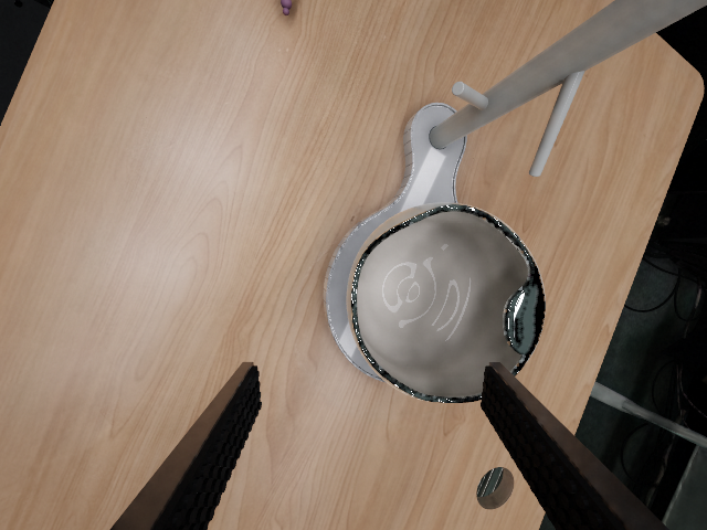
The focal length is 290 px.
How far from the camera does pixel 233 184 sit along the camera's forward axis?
0.772 feet

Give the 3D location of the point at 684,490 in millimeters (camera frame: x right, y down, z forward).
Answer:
(1159, 791, 1029)

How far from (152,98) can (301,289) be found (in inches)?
7.13

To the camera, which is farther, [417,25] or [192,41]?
[417,25]

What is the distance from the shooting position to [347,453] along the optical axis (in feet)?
0.916

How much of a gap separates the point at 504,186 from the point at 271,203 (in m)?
0.230

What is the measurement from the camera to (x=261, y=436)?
257 millimetres

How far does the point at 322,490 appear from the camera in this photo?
0.276 m

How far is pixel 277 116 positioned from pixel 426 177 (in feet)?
0.447

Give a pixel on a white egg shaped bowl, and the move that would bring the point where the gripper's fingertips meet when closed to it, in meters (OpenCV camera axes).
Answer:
[432,262], offset (0.062, -0.050, 0.119)

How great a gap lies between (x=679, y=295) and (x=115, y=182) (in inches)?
78.10

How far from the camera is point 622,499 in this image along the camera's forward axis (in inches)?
2.61

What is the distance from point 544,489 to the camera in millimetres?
83

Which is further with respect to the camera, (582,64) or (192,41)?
(192,41)

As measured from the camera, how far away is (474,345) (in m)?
0.241

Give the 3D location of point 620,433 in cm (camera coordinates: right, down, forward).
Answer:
(118.4, 74.7, 130.4)

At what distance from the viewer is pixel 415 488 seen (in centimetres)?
30.2
